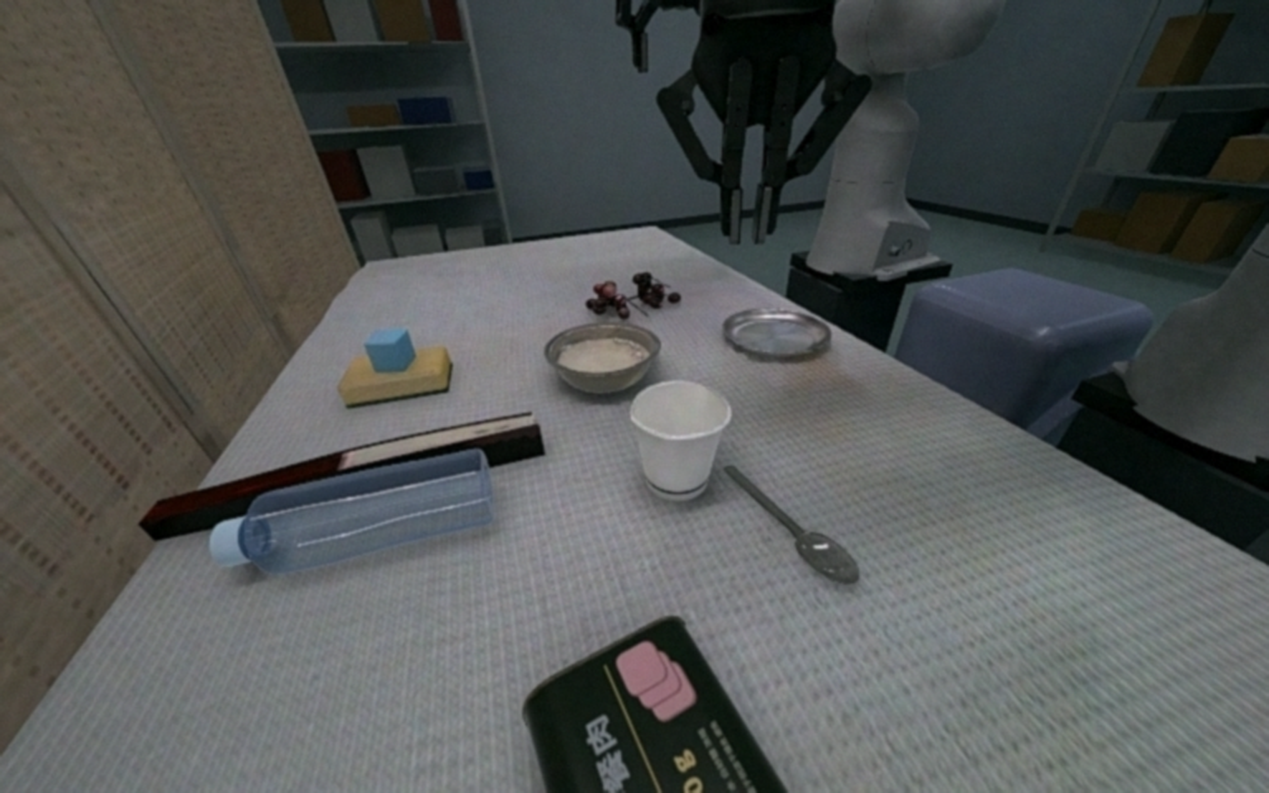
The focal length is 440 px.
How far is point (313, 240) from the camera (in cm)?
120.5
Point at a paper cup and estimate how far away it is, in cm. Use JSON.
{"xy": [694, 427], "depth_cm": 37.9}
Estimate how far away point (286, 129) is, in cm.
113.8
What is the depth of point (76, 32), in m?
0.642
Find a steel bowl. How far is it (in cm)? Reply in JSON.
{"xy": [589, 334], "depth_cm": 56.0}
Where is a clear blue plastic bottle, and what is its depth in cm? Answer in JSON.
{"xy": [311, 539], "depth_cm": 29.2}
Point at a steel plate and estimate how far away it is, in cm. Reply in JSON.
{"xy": [780, 334], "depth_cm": 60.2}
